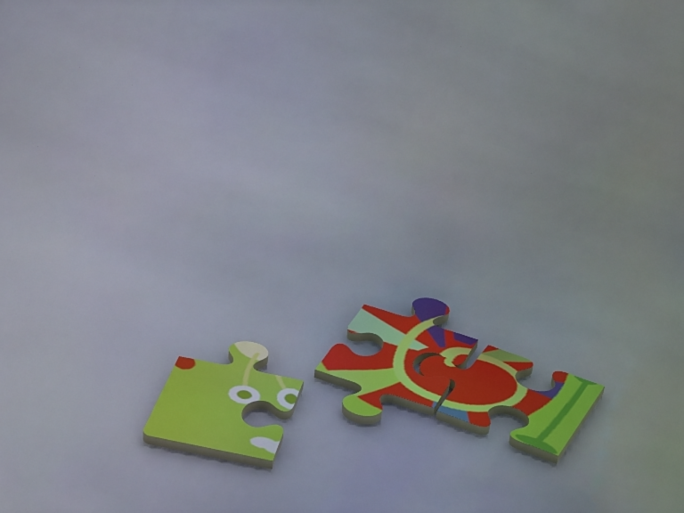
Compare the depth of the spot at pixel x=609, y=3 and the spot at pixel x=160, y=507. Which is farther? spot at pixel x=609, y=3
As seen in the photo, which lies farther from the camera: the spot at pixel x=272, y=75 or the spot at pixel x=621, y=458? spot at pixel x=272, y=75
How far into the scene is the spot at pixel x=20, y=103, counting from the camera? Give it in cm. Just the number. 53.6
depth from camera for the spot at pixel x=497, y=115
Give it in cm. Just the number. 55.3
